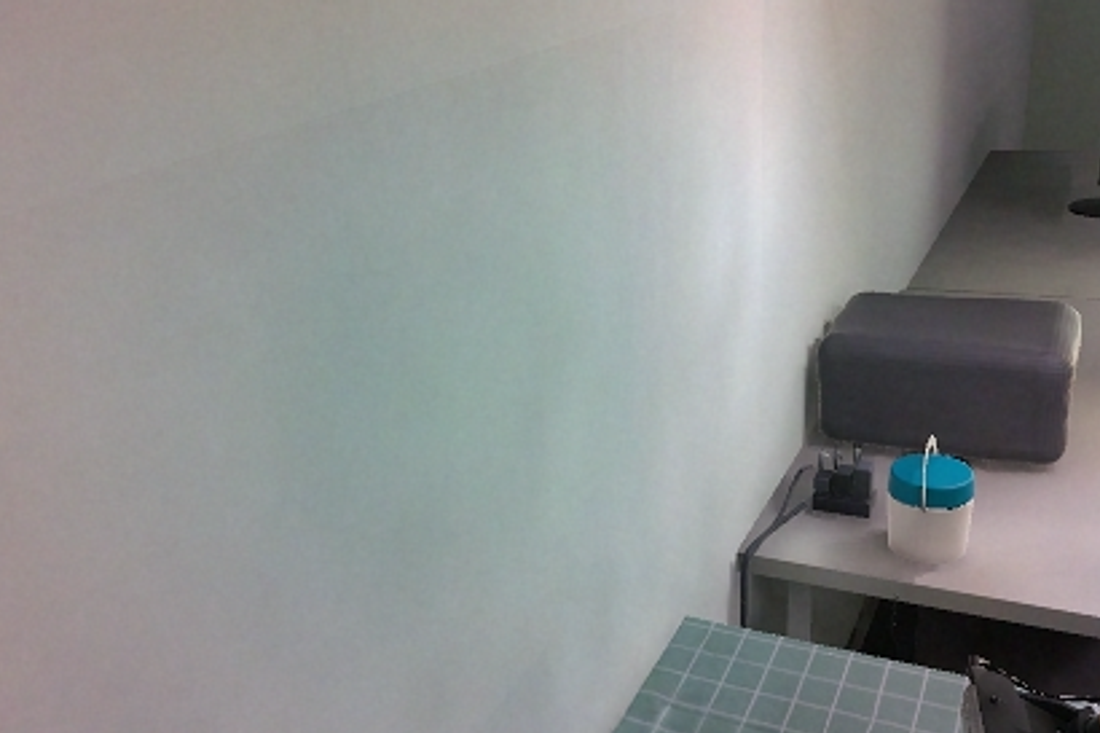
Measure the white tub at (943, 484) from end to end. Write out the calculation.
Physical size ≈ 16.3 cm
Edge pixels: (930, 438), (930, 563)
Apparent size = 563 − 438 = 125 px
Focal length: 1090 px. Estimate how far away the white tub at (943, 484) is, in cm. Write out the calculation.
Depth = focal length × physical size / apparent size = 1090 × 16.3 / 125 = 142.1 cm
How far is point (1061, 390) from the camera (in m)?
1.559
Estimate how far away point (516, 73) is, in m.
0.821
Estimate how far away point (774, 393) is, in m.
1.583
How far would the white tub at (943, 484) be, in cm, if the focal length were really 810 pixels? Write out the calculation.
Depth = focal length × physical size / apparent size = 810 × 16.3 / 125 = 105.6 cm
